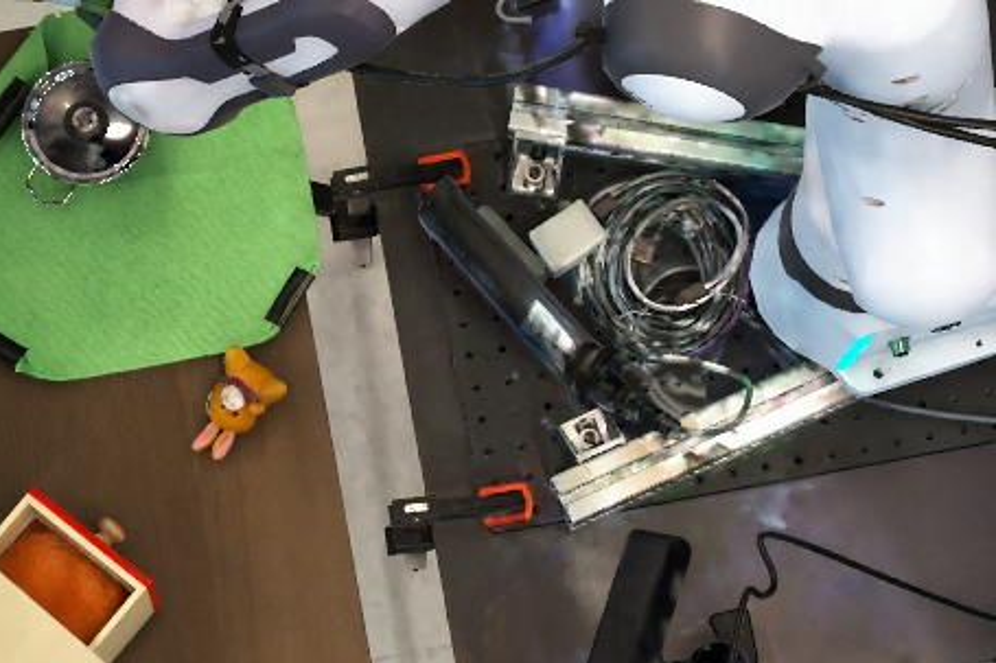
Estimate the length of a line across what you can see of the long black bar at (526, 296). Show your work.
Actual span ≈ 23.8 cm
Opposite edges: (431, 189), (639, 424)
Apparent span = √((639 - 431)² + (424 - 189)²) = 314 px
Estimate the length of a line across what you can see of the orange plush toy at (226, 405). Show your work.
Actual span ≈ 8.1 cm
Opposite edges: (192, 445), (261, 365)
Apparent span = √((261 - 192)² + (445 - 365)²) = 106 px
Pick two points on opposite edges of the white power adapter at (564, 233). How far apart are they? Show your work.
Actual span ≈ 4.0 cm
Opposite edges: (553, 216), (582, 260)
Apparent span = √((582 - 553)² + (260 - 216)²) = 53 px
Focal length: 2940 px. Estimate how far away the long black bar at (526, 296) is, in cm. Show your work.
Distance from the camera = focal length × actual span / apparent span = 2940 × 23.8 / 314 = 222.8 cm
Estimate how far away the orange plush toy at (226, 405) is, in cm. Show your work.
Distance from the camera = focal length × actual span / apparent span = 2940 × 8.1 / 106 = 224.7 cm
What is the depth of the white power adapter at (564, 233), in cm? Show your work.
Distance from the camera = focal length × actual span / apparent span = 2940 × 4.0 / 53 = 221.9 cm
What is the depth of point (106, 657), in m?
2.17
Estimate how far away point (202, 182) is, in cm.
229.2
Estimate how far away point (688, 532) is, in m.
2.23
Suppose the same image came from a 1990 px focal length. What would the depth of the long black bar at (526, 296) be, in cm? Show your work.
Distance from the camera = focal length × actual span / apparent span = 1990 × 23.8 / 314 = 150.8 cm
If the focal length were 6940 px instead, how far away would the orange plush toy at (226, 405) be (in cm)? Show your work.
Distance from the camera = focal length × actual span / apparent span = 6940 × 8.1 / 106 = 530.3 cm
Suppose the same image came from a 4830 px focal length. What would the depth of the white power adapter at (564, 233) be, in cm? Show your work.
Distance from the camera = focal length × actual span / apparent span = 4830 × 4.0 / 53 = 364.5 cm
